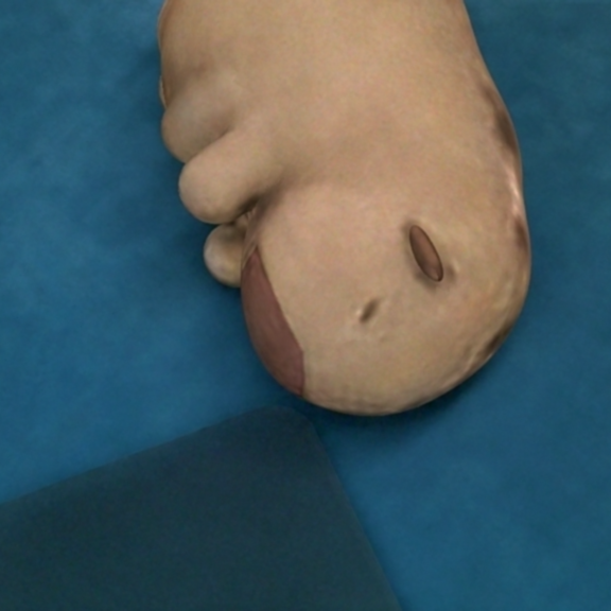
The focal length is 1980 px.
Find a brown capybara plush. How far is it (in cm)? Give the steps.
Location: (378, 156)
Edges: (191, 213), (522, 190)
Apparent span = sqrt((522 - 191)^2 + (213 - 190)^2) = 332 px
Physical span ≈ 13.0 cm
Depth = focal length * physical span / apparent span = 1980 * 13.0 / 332 = 77.5 cm
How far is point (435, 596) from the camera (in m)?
0.77
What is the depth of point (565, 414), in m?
0.81
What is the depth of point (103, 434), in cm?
80.9
